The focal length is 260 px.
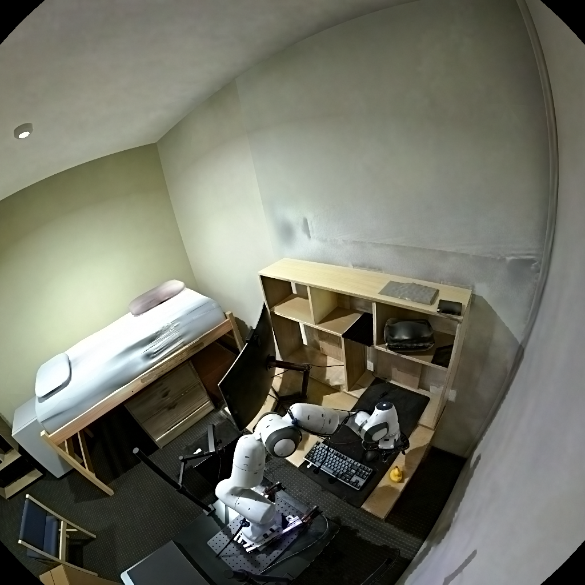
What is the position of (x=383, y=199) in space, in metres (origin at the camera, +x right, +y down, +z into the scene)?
(0.438, -0.449, 1.173)

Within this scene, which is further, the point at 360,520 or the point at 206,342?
the point at 206,342

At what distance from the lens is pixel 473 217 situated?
90.6cm

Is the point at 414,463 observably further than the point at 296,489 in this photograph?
No

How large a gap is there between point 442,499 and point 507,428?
1133mm

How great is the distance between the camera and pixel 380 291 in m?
1.17

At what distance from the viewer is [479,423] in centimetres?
127.2

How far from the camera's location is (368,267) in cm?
141.9

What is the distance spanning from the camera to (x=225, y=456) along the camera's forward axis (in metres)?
1.72

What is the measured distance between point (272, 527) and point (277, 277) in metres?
1.33

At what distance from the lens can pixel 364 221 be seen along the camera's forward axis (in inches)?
51.43

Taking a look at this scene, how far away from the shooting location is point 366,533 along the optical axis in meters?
1.25

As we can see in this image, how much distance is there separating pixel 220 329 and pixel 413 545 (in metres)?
2.41

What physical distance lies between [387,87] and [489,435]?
1854mm

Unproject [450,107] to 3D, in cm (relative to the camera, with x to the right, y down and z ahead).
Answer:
(63.2, -73.9, 74.0)

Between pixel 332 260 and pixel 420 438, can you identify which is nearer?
pixel 420 438

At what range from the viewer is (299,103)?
118.7cm
